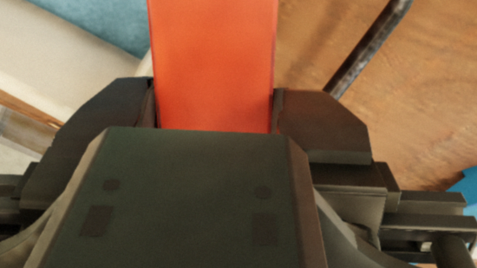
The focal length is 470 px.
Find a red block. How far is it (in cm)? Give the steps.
Location: (196, 32)
Edge pixels: (149, 34), (276, 34)
Apparent size = 276 − 149 = 127 px
Actual size ≈ 2.8 cm
Distance from the camera = focal length × actual size / apparent size = 470 × 2.8 / 127 = 10.4 cm
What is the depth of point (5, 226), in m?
0.091
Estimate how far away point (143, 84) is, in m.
0.115
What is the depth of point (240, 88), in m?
0.112
